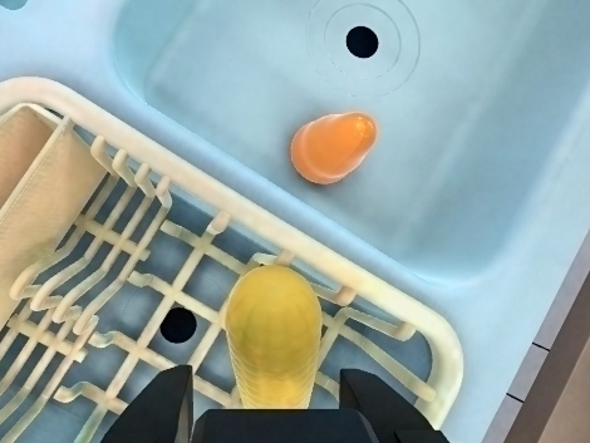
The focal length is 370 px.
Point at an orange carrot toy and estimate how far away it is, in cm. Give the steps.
Position in the image: (318, 156)
Edges: (322, 118), (348, 171)
Apparent size = sqrt((348 - 322)^2 + (171 - 118)^2) = 59 px
True size ≈ 2.6 cm
Distance = focal length * true size / apparent size = 370 * 2.6 / 59 = 16.3 cm
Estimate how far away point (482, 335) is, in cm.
13.6
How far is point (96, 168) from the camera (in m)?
0.144
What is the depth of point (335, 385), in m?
0.171
